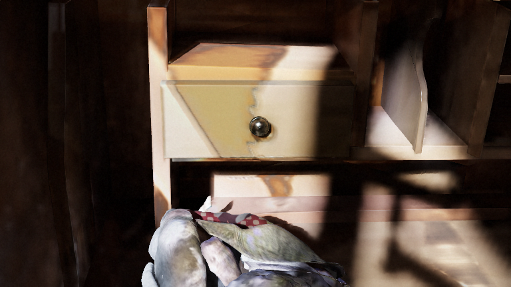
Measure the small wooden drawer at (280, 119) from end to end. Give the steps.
Physical span: about 19.9 cm
Edges: (161, 119), (351, 119)
Span in pixels = 351 - 161 = 190 px
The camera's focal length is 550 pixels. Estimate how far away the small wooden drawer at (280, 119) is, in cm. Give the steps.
Distance from the camera = focal length * physical span / span in pixels = 550 * 19.9 / 190 = 57.6 cm
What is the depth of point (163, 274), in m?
0.55
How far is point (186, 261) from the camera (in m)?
0.53
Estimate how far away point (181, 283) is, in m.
0.53
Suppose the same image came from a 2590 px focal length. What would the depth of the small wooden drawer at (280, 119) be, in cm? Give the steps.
Distance from the camera = focal length * physical span / span in pixels = 2590 * 19.9 / 190 = 271.3 cm
